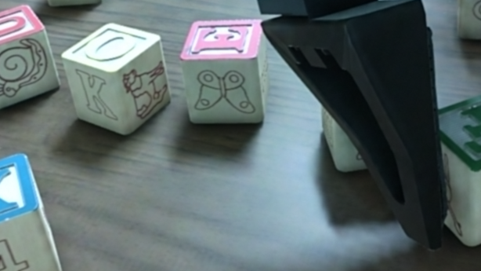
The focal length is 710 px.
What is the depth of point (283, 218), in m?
0.233
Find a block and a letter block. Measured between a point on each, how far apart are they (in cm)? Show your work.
Block: at (131, 82), depth ≈ 27.4 cm
Letter block: at (222, 83), depth ≈ 27.0 cm
Difference across the image ≈ 3.6 cm
Depth difference = 27.4 - 27.0 = 0.4 cm
Distance = sqrt(difference across the image^2 + depth difference^2) = sqrt(3.6^2 + 0.4^2) = 3.6 cm
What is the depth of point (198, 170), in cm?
25.9
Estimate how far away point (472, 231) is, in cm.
21.0
